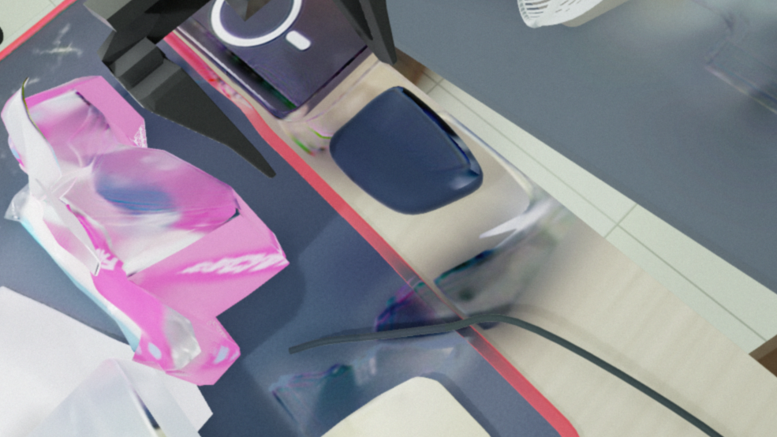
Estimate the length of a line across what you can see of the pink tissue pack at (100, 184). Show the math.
True size ≈ 13.5 cm
Edges: (16, 92), (219, 314)
Apparent size = √((219 - 16)² + (314 - 92)²) = 301 px
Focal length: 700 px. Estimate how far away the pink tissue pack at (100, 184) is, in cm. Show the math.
Distance = focal length · true size / apparent size = 700 · 13.5 / 301 = 31.4 cm
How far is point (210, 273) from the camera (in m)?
0.31
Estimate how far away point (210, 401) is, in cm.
32.4
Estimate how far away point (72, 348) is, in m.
0.34
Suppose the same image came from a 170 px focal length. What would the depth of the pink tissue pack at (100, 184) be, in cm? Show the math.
Distance = focal length · true size / apparent size = 170 · 13.5 / 301 = 7.6 cm
